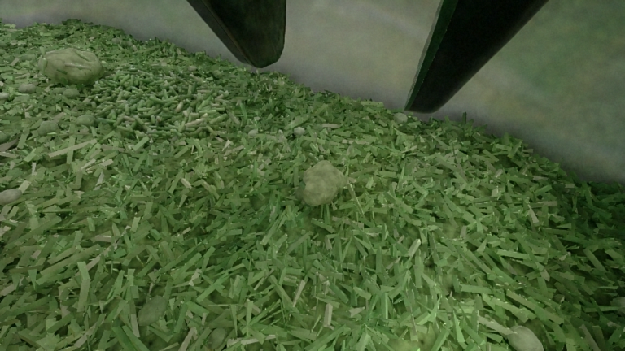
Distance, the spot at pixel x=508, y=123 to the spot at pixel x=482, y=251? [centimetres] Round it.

7 cm

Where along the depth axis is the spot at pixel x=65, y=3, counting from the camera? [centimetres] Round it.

18 cm

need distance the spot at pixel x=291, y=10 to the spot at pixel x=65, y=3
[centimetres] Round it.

19 cm

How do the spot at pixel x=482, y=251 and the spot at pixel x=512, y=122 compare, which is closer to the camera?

the spot at pixel x=482, y=251

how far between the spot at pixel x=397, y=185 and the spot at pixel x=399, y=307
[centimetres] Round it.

4 cm

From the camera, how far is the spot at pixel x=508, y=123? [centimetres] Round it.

10 cm

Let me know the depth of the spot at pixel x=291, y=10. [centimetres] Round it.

12 cm

